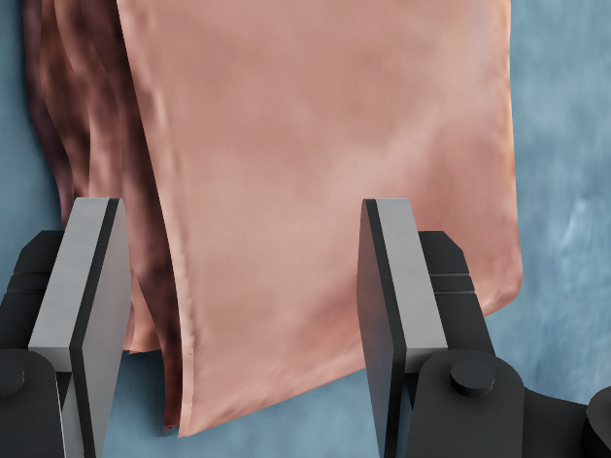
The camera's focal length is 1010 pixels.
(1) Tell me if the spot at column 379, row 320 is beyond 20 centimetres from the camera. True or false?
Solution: false
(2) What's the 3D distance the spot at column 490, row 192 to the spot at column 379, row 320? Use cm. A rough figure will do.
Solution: ~13 centimetres
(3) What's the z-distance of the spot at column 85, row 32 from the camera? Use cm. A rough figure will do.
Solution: ~18 centimetres
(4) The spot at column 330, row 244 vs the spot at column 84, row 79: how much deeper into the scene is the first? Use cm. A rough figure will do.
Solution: ~3 centimetres
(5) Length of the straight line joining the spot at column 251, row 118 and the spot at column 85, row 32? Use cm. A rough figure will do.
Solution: ~3 centimetres
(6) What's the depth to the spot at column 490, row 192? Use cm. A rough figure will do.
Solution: ~26 centimetres
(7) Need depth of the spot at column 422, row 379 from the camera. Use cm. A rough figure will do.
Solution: ~12 centimetres
